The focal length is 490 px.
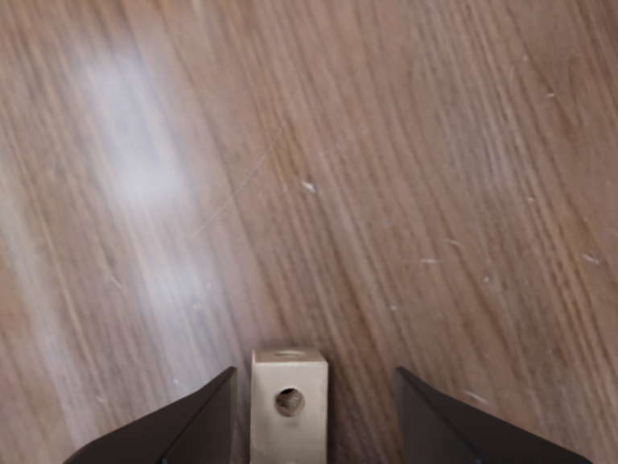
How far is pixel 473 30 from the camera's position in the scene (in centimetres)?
23.6

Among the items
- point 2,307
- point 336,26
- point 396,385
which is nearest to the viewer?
point 396,385

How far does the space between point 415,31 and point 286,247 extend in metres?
0.120

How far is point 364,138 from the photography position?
228 millimetres

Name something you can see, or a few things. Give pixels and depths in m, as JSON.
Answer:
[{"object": "wooden block", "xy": [275, 425], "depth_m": 0.189}]

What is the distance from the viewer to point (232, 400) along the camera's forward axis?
0.506 ft

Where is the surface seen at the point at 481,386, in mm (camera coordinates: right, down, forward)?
(82, 74, 232)

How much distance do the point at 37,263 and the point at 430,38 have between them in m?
0.206

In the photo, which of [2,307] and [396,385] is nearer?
[396,385]

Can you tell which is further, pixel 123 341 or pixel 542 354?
pixel 542 354

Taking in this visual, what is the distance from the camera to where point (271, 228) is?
0.221 m

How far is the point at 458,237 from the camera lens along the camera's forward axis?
9.15 inches

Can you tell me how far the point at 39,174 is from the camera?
0.209 metres

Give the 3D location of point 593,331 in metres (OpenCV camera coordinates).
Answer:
(0.140, 0.049, 0.240)

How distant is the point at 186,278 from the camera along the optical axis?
21.6cm

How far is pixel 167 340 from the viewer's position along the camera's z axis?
0.703 feet

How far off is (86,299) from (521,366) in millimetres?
203
